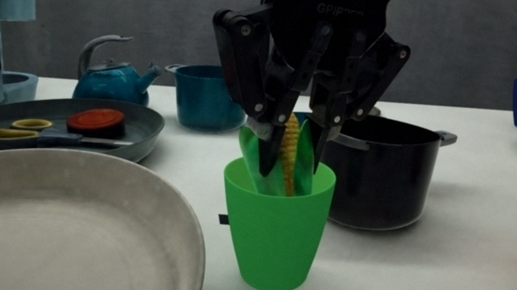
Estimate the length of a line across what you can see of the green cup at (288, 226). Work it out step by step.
True size: about 6.4 cm
Endpoints: (228, 222), (323, 229)
Apparent size = sqrt((323 - 228)^2 + (229 - 222)^2) = 95 px
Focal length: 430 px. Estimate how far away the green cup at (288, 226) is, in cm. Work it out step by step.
Depth = focal length * true size / apparent size = 430 * 6.4 / 95 = 29.0 cm
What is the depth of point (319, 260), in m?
0.339
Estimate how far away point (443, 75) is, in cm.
114.9
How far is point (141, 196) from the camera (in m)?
0.290
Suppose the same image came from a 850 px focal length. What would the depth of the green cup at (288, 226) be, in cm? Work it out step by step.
Depth = focal length * true size / apparent size = 850 * 6.4 / 95 = 57.3 cm
